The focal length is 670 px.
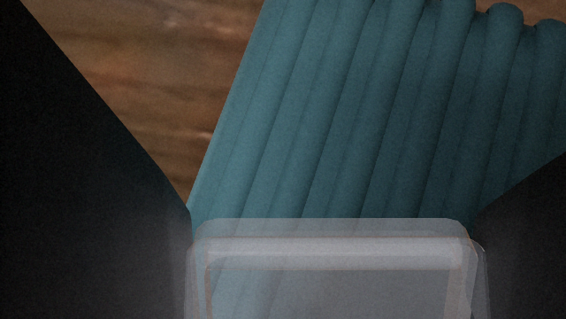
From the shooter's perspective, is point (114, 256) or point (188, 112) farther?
point (188, 112)

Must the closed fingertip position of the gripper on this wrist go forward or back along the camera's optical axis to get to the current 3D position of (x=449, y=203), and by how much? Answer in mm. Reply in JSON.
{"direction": "forward", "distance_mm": 34}

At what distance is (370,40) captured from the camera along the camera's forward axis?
12.5cm

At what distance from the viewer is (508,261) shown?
0.218 ft

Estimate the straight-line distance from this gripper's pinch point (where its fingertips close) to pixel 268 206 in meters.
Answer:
0.04

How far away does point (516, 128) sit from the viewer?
0.12 meters

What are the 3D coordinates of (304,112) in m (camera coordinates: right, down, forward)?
(0.004, -0.009, 0.120)

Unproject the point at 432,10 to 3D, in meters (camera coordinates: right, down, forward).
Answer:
(0.029, -0.029, 0.129)

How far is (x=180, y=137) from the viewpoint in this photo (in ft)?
0.55

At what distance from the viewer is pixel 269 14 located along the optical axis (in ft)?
0.43

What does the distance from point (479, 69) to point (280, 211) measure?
45 millimetres

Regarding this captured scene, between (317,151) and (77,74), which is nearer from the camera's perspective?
(77,74)

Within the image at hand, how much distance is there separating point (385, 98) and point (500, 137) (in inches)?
0.85

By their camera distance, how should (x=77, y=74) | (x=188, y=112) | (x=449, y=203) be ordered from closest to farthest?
(x=77, y=74)
(x=449, y=203)
(x=188, y=112)

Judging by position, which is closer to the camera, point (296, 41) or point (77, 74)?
point (77, 74)

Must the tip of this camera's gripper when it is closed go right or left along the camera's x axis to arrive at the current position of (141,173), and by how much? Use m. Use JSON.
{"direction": "left", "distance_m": 0.017}

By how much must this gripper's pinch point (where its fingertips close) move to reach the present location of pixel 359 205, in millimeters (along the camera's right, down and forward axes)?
(8, -3, 34)

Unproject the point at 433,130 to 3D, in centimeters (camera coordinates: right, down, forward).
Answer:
(2.7, -0.5, 11.8)

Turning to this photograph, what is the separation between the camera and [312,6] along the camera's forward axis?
0.13 meters

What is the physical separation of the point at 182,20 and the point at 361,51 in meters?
0.07

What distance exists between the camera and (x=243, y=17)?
17.8cm

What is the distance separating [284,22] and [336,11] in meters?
0.01

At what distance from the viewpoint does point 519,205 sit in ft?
0.21

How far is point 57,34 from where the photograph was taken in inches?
6.96

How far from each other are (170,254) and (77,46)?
0.13 metres

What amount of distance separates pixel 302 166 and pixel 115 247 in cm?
7.2

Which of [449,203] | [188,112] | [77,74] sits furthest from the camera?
[188,112]
